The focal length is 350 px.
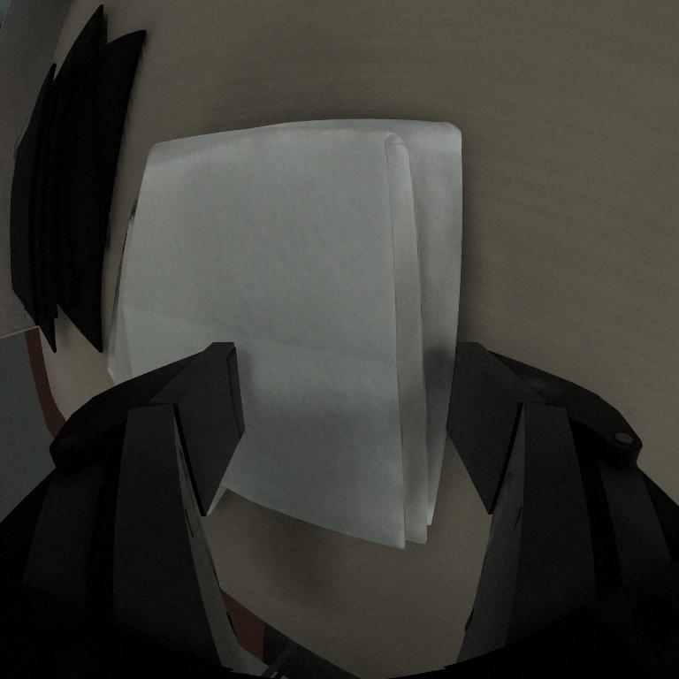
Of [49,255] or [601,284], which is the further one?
[49,255]

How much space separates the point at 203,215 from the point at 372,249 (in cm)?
7.4

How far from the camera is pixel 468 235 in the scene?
0.114 meters

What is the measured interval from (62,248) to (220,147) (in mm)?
262

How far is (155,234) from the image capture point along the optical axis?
0.483 feet

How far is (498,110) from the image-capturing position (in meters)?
0.095

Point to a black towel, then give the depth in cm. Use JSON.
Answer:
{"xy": [114, 64], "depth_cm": 18.8}

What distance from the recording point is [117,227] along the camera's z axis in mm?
232

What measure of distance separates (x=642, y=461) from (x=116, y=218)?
1.171ft

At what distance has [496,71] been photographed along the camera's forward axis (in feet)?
0.297

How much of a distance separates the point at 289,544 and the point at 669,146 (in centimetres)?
29.4

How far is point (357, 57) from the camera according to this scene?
113 mm

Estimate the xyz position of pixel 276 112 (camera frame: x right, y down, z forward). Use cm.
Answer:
(-2.9, -10.6, 13.8)

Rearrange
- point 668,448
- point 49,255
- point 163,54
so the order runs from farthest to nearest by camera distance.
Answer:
point 49,255 → point 163,54 → point 668,448

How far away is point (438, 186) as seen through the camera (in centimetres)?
10.7

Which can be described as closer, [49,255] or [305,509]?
[305,509]

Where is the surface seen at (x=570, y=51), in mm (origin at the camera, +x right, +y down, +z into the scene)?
(81, -101, 74)

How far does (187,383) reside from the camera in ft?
0.209
